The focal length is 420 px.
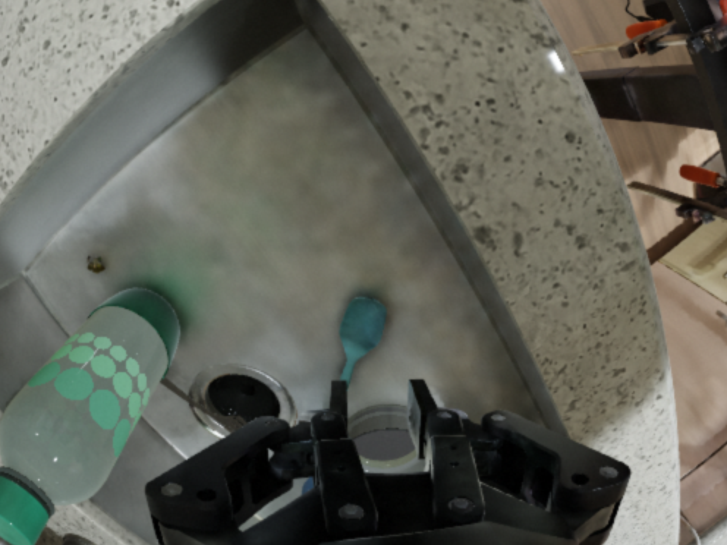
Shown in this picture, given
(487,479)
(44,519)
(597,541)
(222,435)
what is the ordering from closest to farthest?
(597,541), (487,479), (44,519), (222,435)

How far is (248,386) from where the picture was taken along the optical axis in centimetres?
46.9

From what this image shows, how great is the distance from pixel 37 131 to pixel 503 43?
232 millimetres

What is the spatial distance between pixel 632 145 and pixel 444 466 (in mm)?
1257

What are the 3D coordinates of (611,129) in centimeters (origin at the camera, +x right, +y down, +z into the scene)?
(71.0, -39.3, 98.9)

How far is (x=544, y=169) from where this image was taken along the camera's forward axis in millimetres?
179

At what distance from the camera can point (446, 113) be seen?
16.8 centimetres

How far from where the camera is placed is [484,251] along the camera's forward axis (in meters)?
0.193

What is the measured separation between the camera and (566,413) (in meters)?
0.238

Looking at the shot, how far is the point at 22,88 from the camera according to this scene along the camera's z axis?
0.492ft

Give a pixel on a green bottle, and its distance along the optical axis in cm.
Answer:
(49,429), 18.4 cm

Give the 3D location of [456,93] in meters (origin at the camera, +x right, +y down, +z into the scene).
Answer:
(0.041, -0.077, 0.165)

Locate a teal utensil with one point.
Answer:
(361, 311)

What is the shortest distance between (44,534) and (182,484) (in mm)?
438

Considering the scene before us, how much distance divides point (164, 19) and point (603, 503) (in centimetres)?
24.0

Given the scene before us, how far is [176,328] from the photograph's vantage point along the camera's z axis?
0.357 meters

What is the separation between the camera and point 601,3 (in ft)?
2.791

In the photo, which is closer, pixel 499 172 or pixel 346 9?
pixel 346 9

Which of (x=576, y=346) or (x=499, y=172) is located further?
(x=576, y=346)
